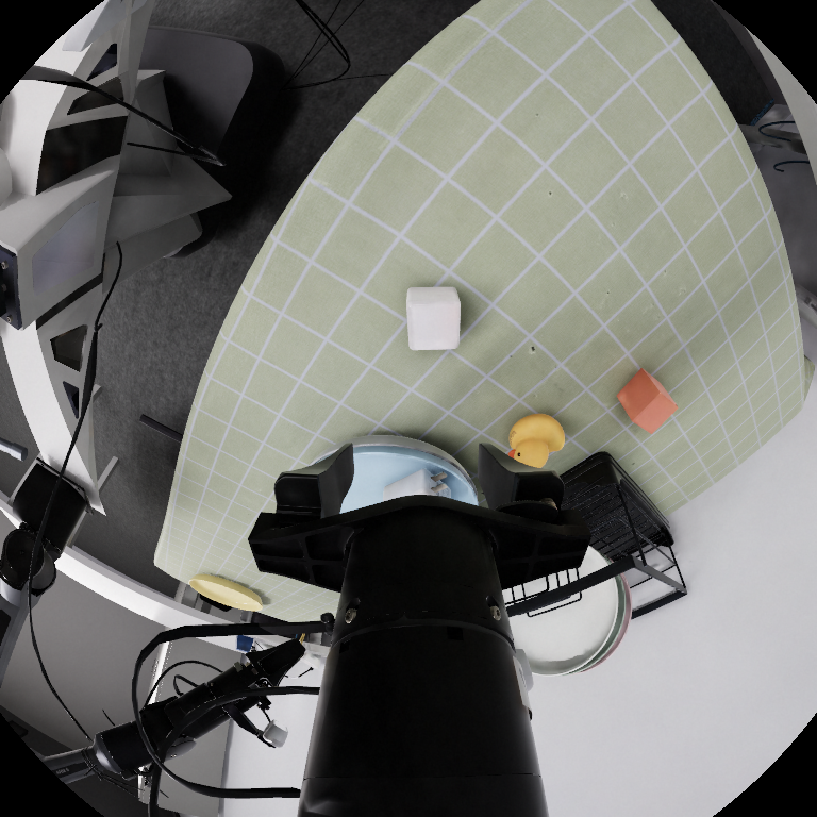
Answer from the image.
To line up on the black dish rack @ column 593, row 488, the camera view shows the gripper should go down.
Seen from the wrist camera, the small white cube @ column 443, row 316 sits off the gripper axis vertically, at 9 centimeters up.
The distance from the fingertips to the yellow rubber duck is 12 centimeters.
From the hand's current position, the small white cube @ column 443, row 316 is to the right.
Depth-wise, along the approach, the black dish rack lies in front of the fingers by 10 centimeters.
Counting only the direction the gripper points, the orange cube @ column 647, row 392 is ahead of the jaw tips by 4 centimeters.
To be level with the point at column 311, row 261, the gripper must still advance 4 centimeters.
